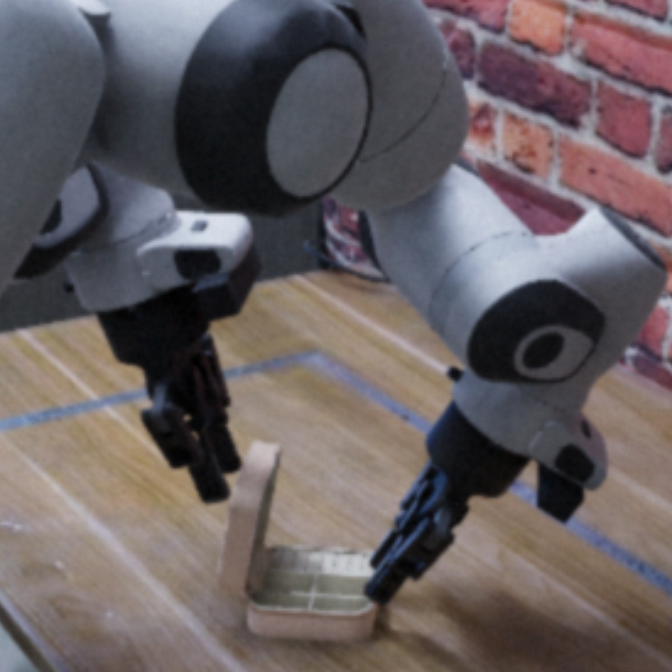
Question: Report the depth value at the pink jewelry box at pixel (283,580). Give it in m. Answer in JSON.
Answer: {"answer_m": 1.30}

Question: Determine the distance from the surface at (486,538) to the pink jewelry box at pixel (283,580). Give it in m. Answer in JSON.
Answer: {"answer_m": 0.20}

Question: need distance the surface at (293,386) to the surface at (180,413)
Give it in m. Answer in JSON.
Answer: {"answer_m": 0.51}

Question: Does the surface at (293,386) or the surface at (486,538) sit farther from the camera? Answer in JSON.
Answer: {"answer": "surface at (293,386)"}

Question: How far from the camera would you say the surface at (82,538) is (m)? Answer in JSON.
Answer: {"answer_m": 1.39}

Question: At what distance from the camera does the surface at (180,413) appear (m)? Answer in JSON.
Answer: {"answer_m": 1.17}

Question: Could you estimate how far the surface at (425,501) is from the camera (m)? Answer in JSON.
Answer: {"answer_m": 1.21}

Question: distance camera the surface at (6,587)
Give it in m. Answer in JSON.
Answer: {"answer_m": 1.32}

